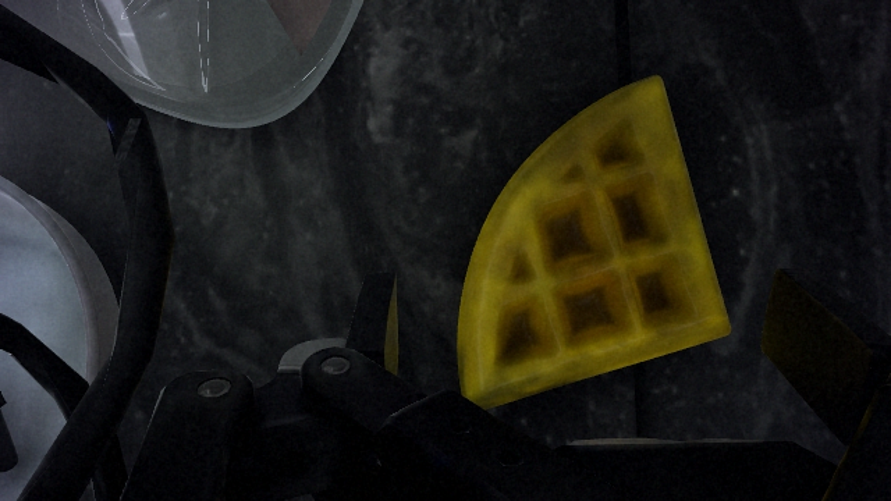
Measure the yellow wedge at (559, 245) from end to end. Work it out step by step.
Physical size ≈ 6.9 cm
Opposite edges: (466, 274), (697, 203)
Size in the image = √((697 - 466)² + (274 - 203)²) = 242 px
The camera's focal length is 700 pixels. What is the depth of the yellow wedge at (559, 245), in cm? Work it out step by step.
Distance from the camera = focal length × physical size / size in the image = 700 × 6.9 / 242 = 20.0 cm
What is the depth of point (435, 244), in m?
0.236
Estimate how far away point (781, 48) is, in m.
0.240
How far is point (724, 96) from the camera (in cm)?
23.9
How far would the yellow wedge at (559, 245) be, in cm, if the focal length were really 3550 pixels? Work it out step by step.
Distance from the camera = focal length × physical size / size in the image = 3550 × 6.9 / 242 = 101.2 cm
